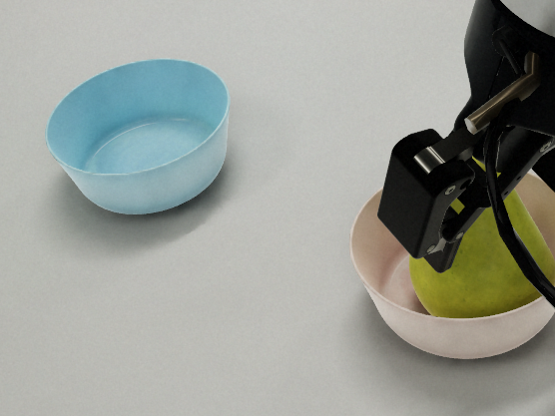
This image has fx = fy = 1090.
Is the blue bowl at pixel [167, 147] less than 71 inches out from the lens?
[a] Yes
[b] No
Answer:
a
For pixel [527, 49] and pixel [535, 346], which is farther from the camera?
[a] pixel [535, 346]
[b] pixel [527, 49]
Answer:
a
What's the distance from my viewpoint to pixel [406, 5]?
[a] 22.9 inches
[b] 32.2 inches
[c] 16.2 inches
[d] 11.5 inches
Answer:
b
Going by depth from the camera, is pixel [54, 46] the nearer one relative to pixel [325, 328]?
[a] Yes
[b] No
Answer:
b
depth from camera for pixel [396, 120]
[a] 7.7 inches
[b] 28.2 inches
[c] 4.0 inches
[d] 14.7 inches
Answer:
b
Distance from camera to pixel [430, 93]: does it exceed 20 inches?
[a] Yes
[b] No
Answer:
a
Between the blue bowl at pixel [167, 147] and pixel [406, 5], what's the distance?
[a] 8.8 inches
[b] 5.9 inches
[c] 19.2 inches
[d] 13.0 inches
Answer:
a
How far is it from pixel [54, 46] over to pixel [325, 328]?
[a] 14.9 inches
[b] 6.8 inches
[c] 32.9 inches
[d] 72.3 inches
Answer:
a
